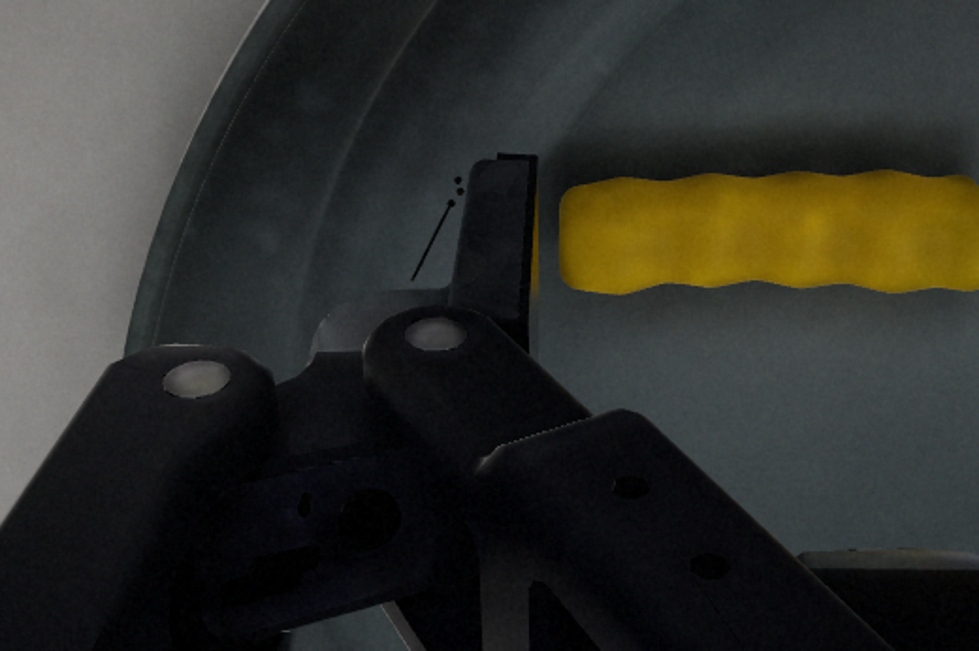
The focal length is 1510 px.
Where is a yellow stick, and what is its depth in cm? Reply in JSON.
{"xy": [870, 215], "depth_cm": 18.1}
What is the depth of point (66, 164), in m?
0.196
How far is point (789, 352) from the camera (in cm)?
20.1
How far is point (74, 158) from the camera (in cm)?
19.6
